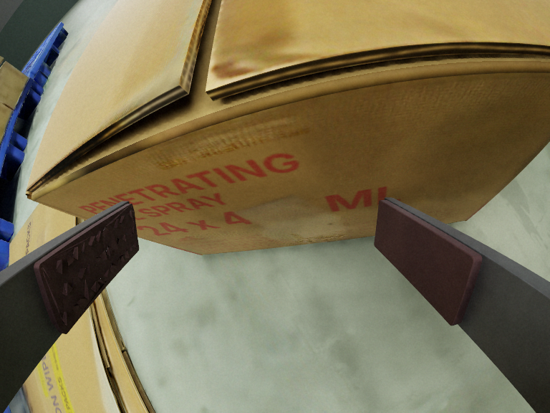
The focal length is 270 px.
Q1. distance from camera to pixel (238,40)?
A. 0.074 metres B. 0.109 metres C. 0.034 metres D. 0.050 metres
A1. A. 0.074 metres

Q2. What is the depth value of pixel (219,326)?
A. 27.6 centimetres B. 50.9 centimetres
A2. A. 27.6 centimetres

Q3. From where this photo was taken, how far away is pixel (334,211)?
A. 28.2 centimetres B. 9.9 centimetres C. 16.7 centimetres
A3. C. 16.7 centimetres

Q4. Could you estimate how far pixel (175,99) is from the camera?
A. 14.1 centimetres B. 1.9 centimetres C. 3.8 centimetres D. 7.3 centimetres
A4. D. 7.3 centimetres

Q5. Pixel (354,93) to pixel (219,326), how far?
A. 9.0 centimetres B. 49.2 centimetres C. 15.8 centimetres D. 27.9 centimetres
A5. D. 27.9 centimetres

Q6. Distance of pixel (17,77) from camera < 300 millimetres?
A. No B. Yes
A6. A. No

